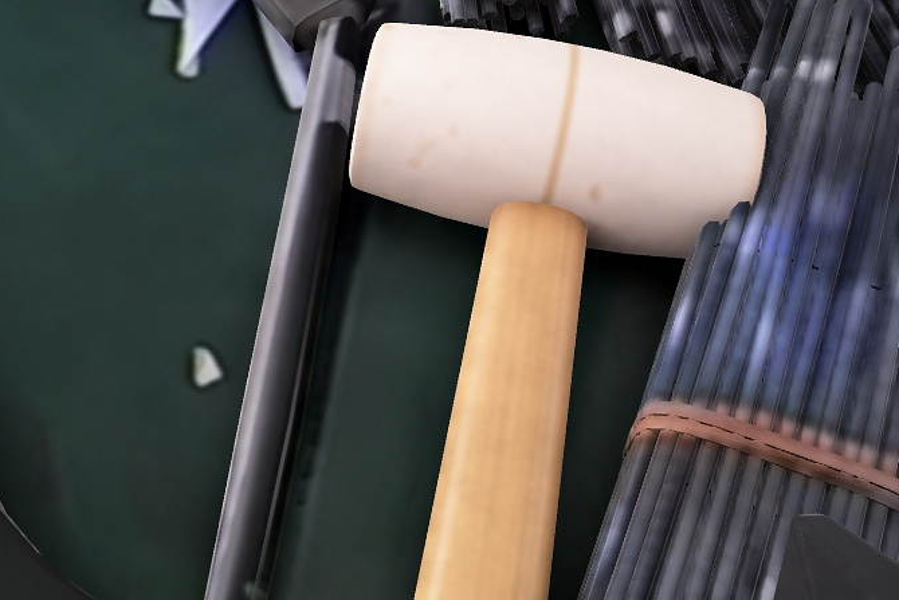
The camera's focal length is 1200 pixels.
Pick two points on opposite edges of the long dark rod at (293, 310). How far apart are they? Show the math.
Physical size: about 1.4 cm
Edge pixels: (263, 305), (321, 316)
Size in pixels = sqrt((321 - 263)^2 + (316 - 305)^2) = 59 px
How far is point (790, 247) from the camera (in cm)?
24.4
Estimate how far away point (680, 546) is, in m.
0.215
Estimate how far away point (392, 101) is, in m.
0.251
